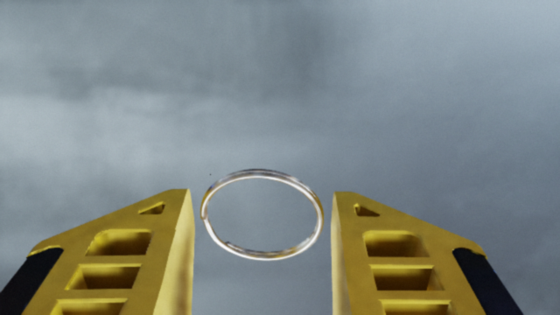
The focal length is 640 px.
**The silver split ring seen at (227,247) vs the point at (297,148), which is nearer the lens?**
silver split ring seen at (227,247)

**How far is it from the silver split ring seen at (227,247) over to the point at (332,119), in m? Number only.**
0.045

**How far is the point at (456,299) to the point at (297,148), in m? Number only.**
0.083

